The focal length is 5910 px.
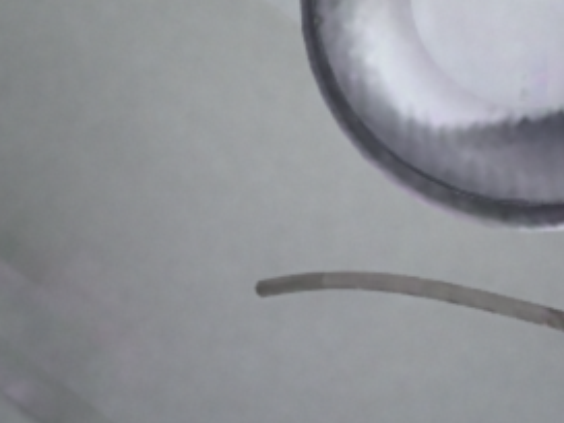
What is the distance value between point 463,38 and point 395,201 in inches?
13.93

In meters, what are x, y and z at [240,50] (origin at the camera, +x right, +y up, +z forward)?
(-0.012, 0.047, 1.739)

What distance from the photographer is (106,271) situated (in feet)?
5.672

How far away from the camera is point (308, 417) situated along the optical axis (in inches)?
67.73

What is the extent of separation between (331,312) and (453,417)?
0.047 meters

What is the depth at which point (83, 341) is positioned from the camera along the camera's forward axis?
1.725m

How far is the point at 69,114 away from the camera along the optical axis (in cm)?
173.7

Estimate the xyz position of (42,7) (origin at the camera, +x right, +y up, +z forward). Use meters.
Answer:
(-0.071, 0.060, 1.743)

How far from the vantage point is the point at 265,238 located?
1.730 metres

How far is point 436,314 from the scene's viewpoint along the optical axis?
1.725m

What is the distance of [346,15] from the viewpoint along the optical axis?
1.428m

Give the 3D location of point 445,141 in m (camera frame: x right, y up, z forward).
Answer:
(0.039, 0.017, 1.422)

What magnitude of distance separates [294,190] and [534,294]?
0.076 meters

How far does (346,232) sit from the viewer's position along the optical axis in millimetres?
1729

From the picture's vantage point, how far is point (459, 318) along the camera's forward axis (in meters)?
1.724
